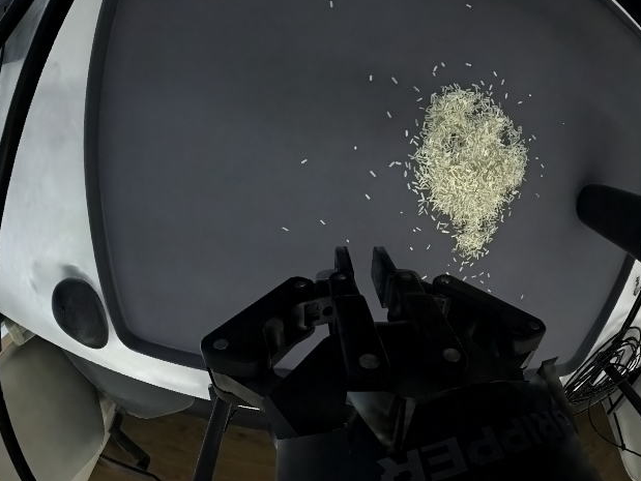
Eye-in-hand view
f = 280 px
how far is the black cable at column 590, row 372 from the black tumbler at column 637, row 216 in real life
18.4 inches
Give the depth of the black computer mouse at column 83, row 313 relative to the camera.
11.3 inches
need distance the spot at pixel column 413, row 94 to the black computer mouse at column 83, row 313
18.9 inches
How much depth separates the black tumbler at column 637, row 216 from the black cable at column 590, row 372?
8.4 inches
Could you estimate how far the spot at pixel column 179, row 461 is from the camera?
47.6 inches
